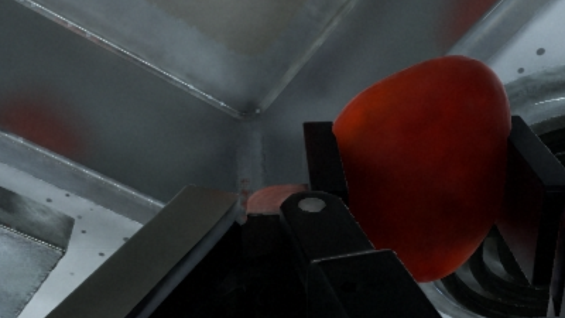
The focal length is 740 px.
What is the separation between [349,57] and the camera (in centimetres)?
28.9

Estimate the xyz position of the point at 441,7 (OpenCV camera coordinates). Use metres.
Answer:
(0.054, -0.051, 0.252)

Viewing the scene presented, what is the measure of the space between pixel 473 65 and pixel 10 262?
19.4 cm

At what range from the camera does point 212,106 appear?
32.9 cm

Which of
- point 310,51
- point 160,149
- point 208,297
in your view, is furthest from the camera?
point 310,51

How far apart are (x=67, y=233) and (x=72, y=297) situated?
19.0cm

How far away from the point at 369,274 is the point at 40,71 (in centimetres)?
21.6

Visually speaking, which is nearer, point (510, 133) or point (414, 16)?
point (510, 133)

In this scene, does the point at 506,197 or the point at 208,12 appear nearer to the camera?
the point at 506,197

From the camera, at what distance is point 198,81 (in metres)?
0.325

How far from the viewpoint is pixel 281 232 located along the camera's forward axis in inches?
4.90

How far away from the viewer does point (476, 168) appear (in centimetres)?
14.6

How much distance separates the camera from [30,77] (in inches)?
10.89

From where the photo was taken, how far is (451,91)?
0.485 feet

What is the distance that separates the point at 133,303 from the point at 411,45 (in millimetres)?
185

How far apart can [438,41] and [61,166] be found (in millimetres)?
138

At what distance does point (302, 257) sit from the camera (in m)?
0.110

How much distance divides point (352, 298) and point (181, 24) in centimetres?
23.1

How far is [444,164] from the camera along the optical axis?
0.470ft

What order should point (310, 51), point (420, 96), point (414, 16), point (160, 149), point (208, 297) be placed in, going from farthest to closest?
1. point (310, 51)
2. point (160, 149)
3. point (414, 16)
4. point (420, 96)
5. point (208, 297)

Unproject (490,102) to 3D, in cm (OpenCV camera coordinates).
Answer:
(4.2, -1.1, 14.9)

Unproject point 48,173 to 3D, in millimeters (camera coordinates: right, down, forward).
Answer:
(-85, 5, 268)
